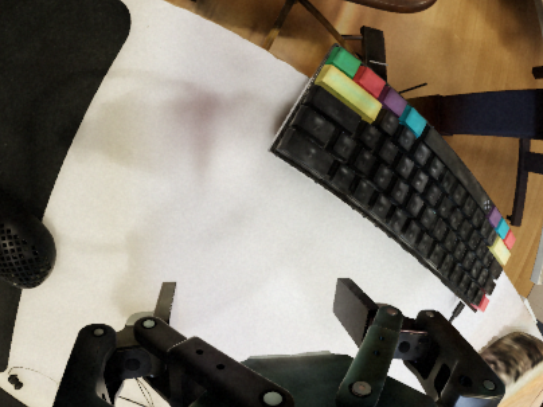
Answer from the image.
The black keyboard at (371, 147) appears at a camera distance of 8 inches.
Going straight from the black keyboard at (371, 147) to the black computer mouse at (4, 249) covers 11 inches.
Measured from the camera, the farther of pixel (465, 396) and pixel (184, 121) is pixel (184, 121).
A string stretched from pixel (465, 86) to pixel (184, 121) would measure 54 inches.
